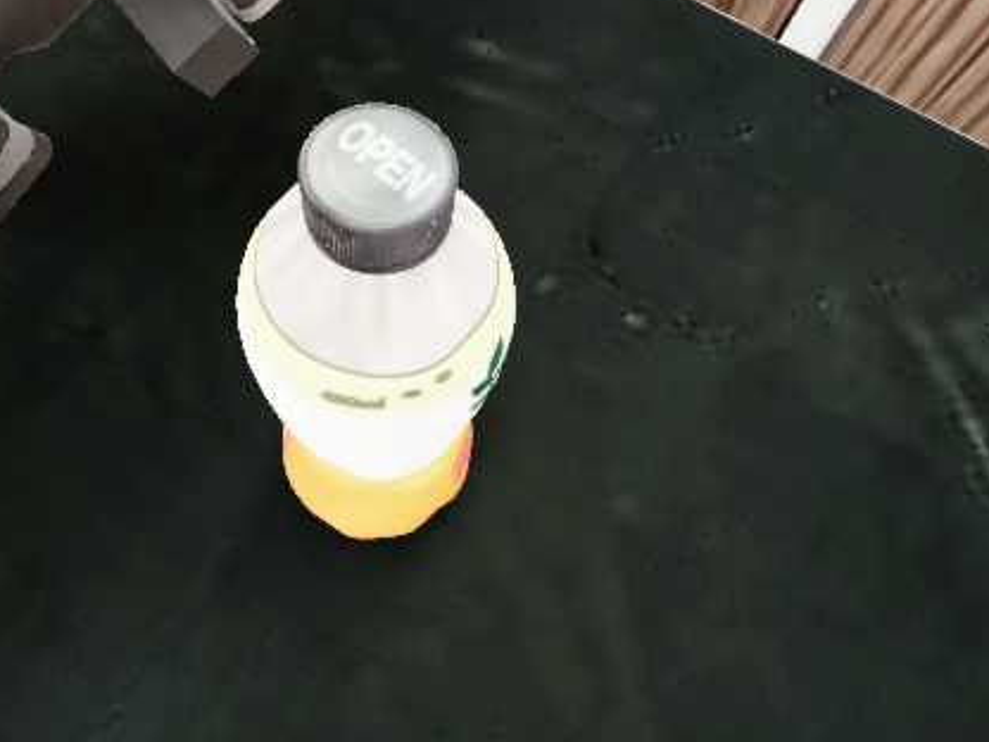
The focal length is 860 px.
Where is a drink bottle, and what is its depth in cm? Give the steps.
Position in the image: (312, 343)
Endpoints: (247, 357), (501, 365)
Size in the image = √((501 − 247)² + (365 − 357)²) = 254 px
True size ≈ 5.9 cm
Depth = focal length × true size ÷ size in the image = 860 × 5.9 ÷ 254 = 20.0 cm
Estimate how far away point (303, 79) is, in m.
0.406
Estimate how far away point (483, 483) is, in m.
0.331
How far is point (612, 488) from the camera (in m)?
0.335
